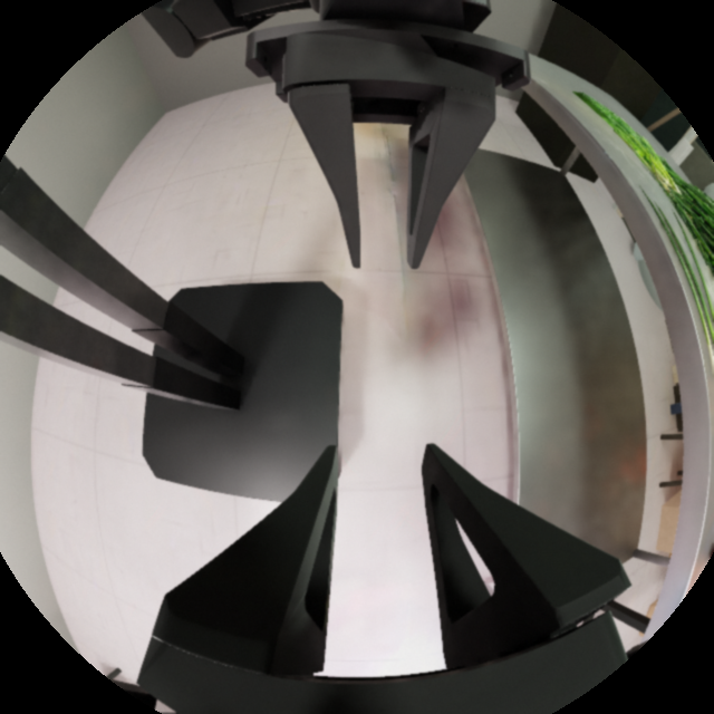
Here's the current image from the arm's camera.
Tell me the distance from the viewpoint to the surface at 213,483. No need to be exact. ~63 cm.
how far the surface at 181,375 from the surface at 634,468
No need to be exact. ~141 cm.
Depth reading at the surface at 425,491? No need to be exact. ~9 cm.
